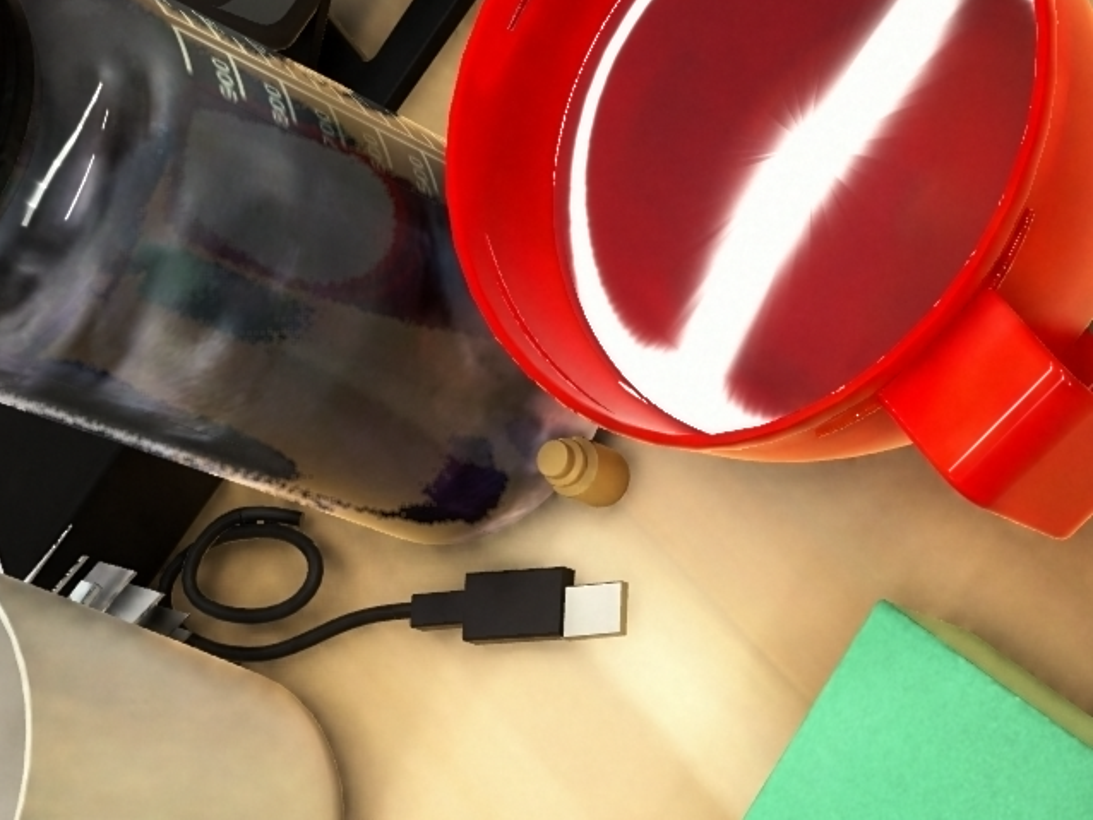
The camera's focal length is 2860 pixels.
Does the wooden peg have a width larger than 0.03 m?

No

